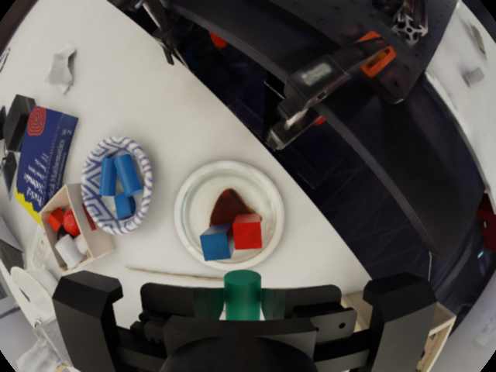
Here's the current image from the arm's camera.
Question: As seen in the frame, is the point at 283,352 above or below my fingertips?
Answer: Below.

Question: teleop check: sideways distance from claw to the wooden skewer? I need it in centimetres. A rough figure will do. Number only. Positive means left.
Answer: +12

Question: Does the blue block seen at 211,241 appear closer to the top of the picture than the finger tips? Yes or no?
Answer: Yes.

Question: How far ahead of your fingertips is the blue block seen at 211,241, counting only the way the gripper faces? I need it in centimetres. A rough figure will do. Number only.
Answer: 6

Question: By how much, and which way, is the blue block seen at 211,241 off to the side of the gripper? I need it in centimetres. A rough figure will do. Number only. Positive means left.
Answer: +4

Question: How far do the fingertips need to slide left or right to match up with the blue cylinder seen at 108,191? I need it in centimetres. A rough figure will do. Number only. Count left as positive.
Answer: +22

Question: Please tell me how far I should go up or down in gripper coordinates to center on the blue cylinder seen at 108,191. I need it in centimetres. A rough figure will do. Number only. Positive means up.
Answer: +9

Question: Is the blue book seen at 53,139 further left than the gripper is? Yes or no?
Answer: Yes.

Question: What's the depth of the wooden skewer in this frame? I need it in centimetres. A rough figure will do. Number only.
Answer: 29

